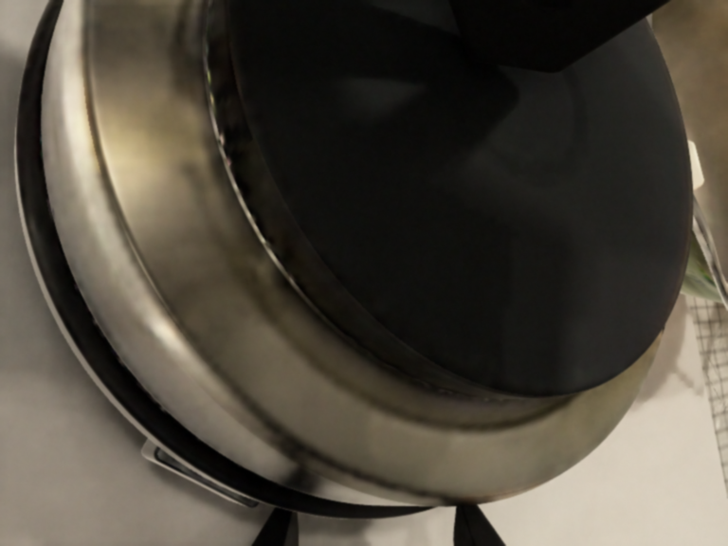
Alignment to pixel <634, 200>, two components please: lateral and vertical. Answer in a sentence.
Adjust 0.045 m right and 0.072 m up.
Is the target, pixel <571, 474>, left or right of where the fingers are? Tell me briefly.
right
Distance from the jaw tips to pixel <368, 531> along the approach axis? Tell me briefly.
0.011 m in the pointing direction.
Shift needed to aim at pixel <368, 531>, excluding any forward motion? Answer in a sentence.
Slide 0.002 m left and 0.019 m down.
